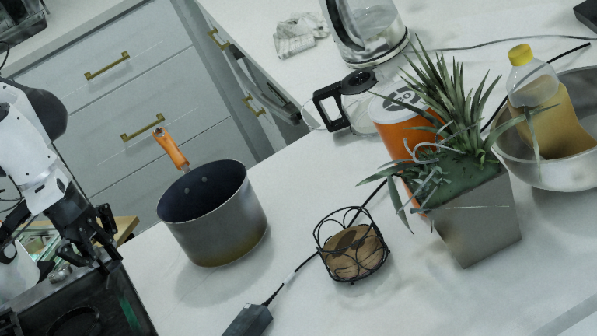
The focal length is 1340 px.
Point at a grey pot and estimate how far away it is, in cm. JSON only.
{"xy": [200, 219], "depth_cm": 245.9}
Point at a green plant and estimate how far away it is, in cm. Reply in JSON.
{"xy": [448, 183], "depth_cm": 213.2}
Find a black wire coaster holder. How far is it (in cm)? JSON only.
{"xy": [351, 281], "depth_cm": 230.3}
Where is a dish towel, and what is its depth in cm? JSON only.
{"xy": [304, 22], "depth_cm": 318.4}
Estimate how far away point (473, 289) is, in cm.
216.1
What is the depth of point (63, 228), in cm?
236.4
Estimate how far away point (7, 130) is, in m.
2.29
